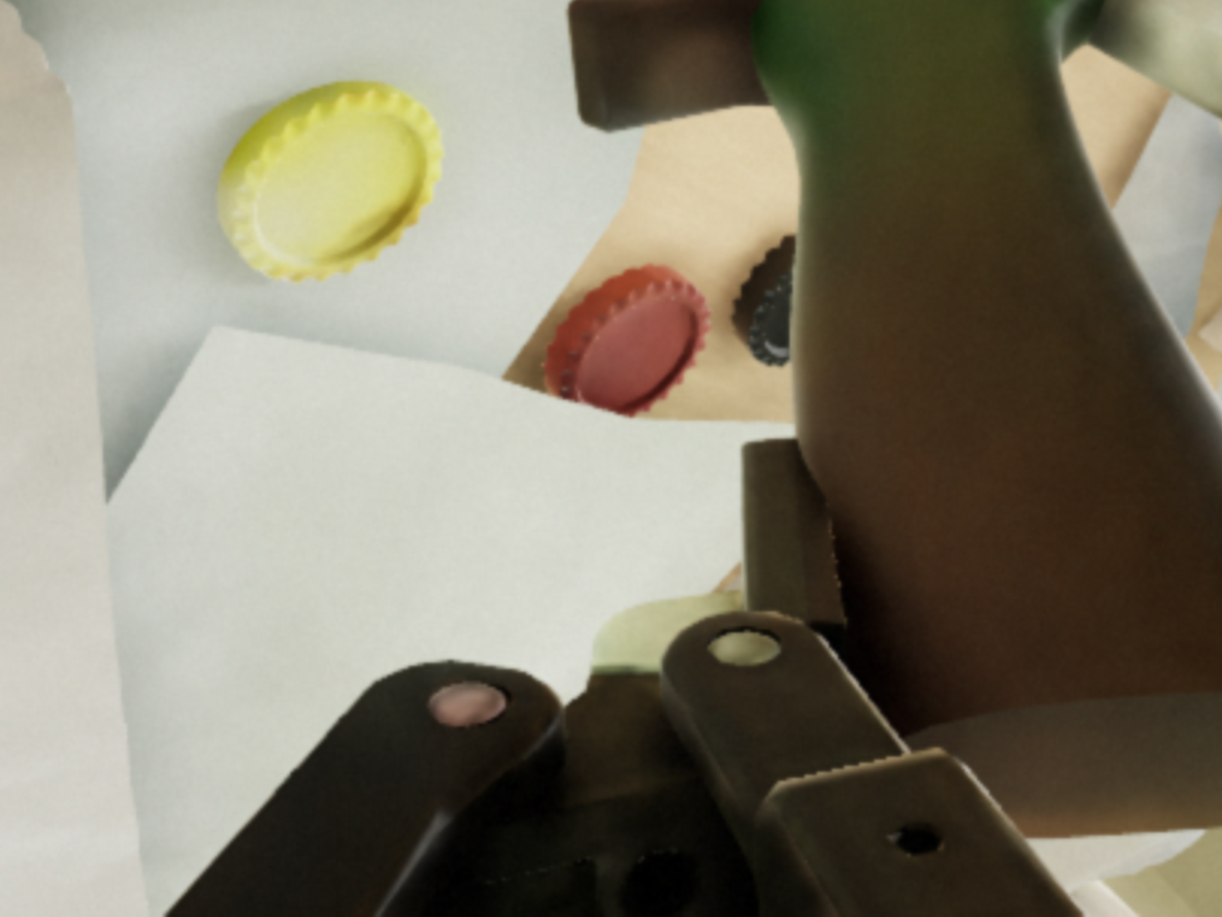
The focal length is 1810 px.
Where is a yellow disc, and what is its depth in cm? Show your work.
Position in the image: (328, 140)
Opposite edges: (246, 263), (412, 97)
Size in pixels = √((412 - 246)² + (263 - 97)²) = 235 px
Physical size ≈ 3.2 cm
Distance from the camera = focal length · physical size / size in pixels = 1810 · 3.2 / 235 = 24.6 cm
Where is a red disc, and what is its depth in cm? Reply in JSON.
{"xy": [621, 331], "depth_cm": 31.4}
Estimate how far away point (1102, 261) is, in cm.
16.8
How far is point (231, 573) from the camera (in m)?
0.280
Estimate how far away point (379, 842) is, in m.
0.104
